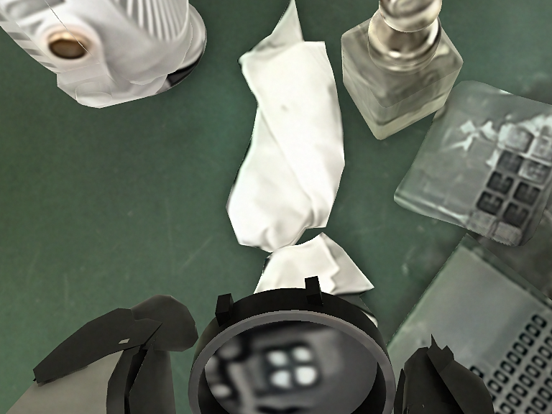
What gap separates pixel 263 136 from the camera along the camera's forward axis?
0.345m

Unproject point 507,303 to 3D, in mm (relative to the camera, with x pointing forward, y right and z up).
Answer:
(312, 134, -56)

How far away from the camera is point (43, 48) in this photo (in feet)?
0.713

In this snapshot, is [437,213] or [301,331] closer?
[301,331]

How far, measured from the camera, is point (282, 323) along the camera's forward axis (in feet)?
0.406

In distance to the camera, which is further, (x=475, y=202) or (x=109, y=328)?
(x=475, y=202)

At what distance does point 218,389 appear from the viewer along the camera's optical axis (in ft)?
0.433

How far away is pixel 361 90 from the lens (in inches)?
11.87

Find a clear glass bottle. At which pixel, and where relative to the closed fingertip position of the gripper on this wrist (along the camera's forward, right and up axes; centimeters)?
[369, 93], offset (16.0, 4.6, 10.0)

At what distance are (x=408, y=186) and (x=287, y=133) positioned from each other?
82 mm

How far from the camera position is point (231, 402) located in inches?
5.26

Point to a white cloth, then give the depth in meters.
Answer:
(301,109), 0.340 meters

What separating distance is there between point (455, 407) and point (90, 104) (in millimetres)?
197

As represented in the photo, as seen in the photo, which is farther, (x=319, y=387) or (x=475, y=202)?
(x=475, y=202)

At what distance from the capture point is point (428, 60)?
264 mm

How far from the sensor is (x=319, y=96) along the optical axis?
33.4 centimetres

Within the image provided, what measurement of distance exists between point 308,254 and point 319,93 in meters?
0.101

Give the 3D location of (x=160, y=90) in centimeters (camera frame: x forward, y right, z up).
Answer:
(35.9, -7.7, 7.8)

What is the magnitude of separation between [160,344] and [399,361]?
25.3 cm
